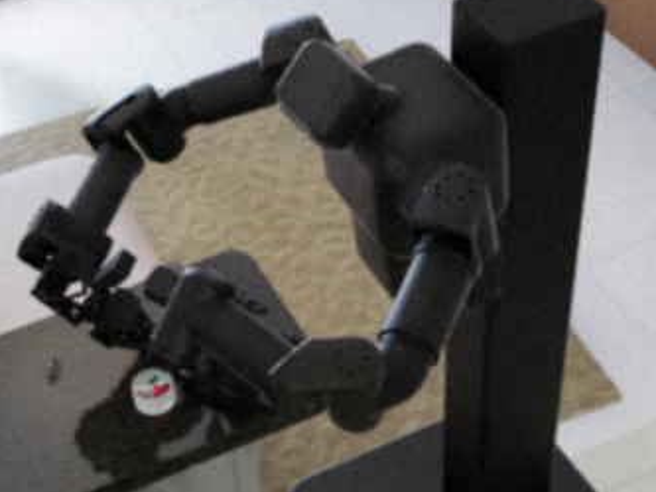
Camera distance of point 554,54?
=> 1.85 metres.
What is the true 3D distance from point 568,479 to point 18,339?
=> 1.28 metres.
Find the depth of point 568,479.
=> 2.77 metres.
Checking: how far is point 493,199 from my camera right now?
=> 1.90 metres.
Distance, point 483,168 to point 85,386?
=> 0.75 metres.
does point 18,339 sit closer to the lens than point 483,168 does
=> No.
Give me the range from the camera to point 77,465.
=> 1.94 metres.
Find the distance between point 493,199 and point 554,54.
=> 0.23 metres.
